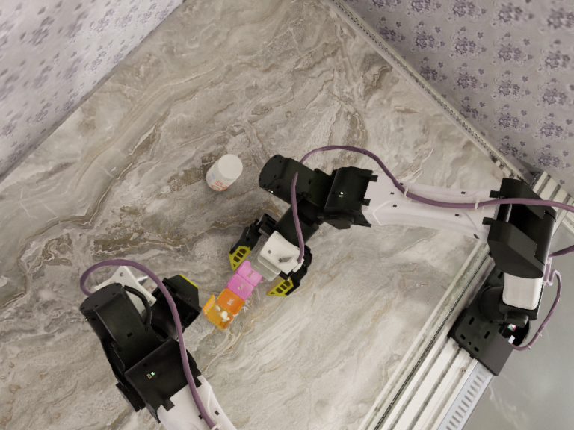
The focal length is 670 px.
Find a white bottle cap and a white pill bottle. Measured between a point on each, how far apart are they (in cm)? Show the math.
White bottle cap: at (224, 167), depth ≈ 105.6 cm
White pill bottle: at (213, 183), depth ≈ 110.1 cm
Gap in the image plane ≈ 3.2 cm
Depth gap = 110.1 − 105.6 = 4.5 cm
Distance = √(gap in the image plane² + depth gap²) = √(3.2² + 4.5²) = 5.5 cm
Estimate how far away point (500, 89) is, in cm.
127.8
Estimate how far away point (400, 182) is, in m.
0.927
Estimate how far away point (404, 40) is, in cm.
133.6
